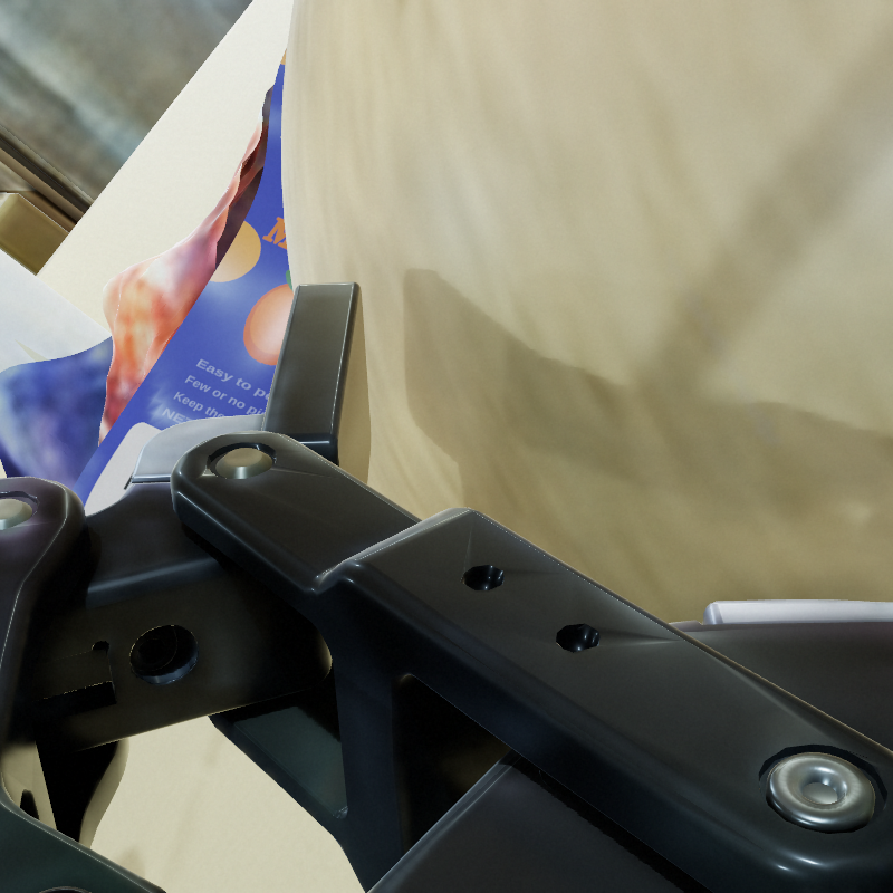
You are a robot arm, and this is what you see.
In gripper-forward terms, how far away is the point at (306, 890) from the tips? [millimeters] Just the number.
102

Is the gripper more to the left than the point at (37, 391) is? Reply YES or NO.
NO.

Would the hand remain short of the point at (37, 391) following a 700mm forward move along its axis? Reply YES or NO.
NO.

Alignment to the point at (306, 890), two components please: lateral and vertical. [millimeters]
left by 73, down by 220

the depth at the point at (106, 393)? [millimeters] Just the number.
533

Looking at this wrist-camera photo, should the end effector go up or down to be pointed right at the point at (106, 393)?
down

